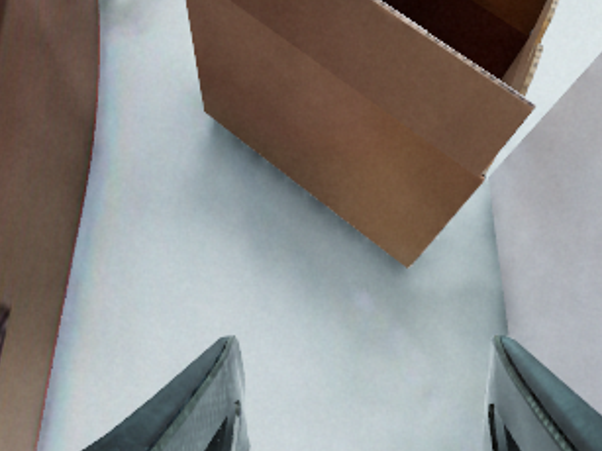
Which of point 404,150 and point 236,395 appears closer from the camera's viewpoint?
point 236,395

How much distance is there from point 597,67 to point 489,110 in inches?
3.33

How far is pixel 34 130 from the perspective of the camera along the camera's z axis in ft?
0.97

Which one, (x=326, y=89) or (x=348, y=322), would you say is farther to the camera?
(x=348, y=322)

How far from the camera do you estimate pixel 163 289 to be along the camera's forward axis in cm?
39.0

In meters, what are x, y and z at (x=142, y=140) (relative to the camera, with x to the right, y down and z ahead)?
(-0.130, -0.071, 0.425)

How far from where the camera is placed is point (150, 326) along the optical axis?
1.253 feet

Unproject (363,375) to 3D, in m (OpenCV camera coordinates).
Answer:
(0.047, 0.110, 0.367)

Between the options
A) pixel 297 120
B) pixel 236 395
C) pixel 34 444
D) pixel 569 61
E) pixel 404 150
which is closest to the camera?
pixel 236 395

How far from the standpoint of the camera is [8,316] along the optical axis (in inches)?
11.37

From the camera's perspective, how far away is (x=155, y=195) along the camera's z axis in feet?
1.35

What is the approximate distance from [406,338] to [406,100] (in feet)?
0.66

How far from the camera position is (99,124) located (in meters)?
0.43

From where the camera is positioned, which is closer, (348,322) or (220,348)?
(220,348)

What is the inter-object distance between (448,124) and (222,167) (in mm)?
227

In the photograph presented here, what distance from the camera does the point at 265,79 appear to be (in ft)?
1.02

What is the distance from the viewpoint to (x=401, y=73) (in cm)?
23.0

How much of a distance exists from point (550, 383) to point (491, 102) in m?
0.16

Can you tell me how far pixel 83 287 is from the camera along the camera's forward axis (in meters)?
0.39

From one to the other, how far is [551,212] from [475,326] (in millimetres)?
116

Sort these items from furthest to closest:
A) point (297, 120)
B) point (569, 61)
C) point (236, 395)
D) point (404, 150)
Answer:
point (569, 61)
point (297, 120)
point (404, 150)
point (236, 395)

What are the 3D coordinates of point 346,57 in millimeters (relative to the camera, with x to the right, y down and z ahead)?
(23, -84, 247)

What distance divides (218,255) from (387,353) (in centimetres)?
14.9
